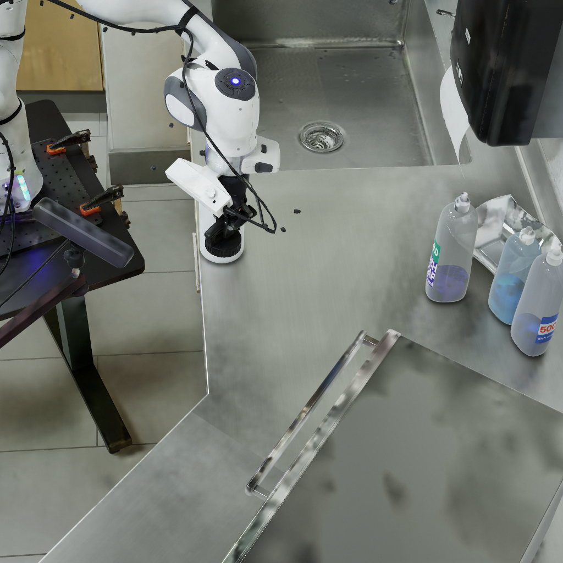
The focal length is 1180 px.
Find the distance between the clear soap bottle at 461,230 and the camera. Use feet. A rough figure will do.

7 feet

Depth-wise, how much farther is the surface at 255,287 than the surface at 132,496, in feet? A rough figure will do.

1 foot

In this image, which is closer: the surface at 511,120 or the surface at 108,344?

the surface at 511,120

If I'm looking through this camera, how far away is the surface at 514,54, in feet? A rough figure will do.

7 feet

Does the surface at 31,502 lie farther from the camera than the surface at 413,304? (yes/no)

yes

